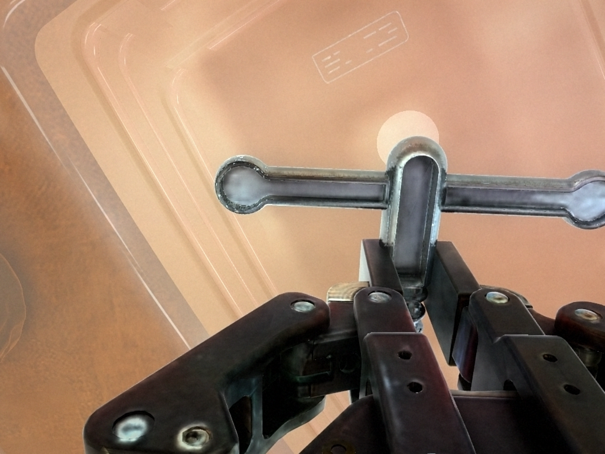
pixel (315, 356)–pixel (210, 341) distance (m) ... 0.026
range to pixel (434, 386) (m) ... 0.087
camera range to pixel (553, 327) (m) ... 0.124
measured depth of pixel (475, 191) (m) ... 0.153
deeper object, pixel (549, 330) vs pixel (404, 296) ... pixel (404, 296)
